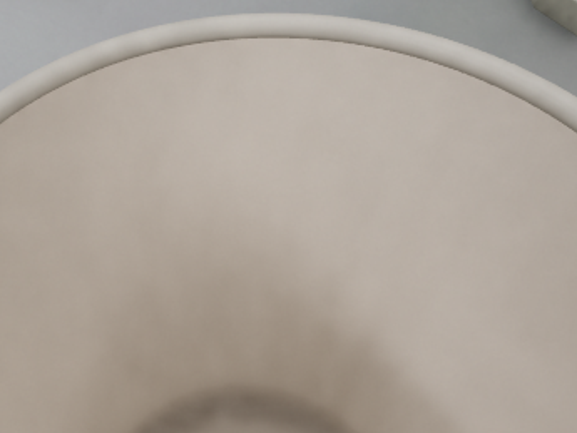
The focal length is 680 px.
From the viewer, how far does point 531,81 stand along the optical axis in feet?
0.292

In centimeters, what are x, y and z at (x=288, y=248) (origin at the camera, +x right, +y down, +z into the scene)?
(0.0, 0.6, 12.1)

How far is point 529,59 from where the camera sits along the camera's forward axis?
217mm

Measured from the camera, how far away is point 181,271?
12.0 cm

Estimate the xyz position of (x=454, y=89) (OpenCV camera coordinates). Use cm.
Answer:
(2.1, -1.6, 9.5)

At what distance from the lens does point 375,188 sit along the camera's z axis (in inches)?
4.28

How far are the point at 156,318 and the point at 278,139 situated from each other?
0.138 feet

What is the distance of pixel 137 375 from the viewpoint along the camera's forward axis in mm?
130

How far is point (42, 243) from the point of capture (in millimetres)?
94

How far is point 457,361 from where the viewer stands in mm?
113

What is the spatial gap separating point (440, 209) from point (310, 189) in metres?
0.020

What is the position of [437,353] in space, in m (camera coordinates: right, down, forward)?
(0.024, 0.023, 0.117)

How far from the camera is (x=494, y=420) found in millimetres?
107

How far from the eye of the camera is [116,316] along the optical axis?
4.57 inches
